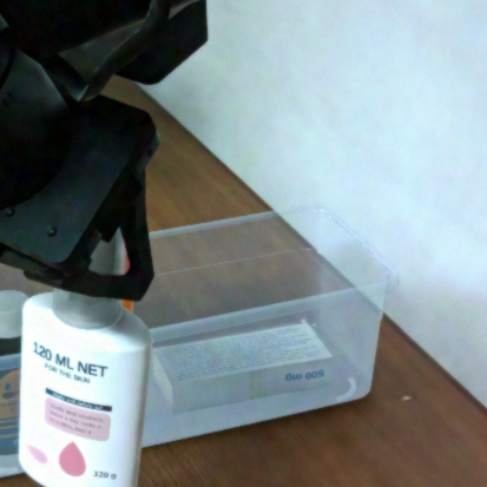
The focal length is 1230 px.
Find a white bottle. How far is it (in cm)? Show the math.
Position in the image: (86, 435)
Opposite edges: (20, 392), (145, 406)
Apparent size = √((145 - 20)² + (406 - 392)²) = 126 px
Actual size ≈ 6.1 cm
Depth = focal length × actual size / apparent size = 1230 × 6.1 / 126 = 59.5 cm
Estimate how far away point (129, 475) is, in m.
0.573
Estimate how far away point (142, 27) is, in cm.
35.1
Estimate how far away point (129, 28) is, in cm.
45.6
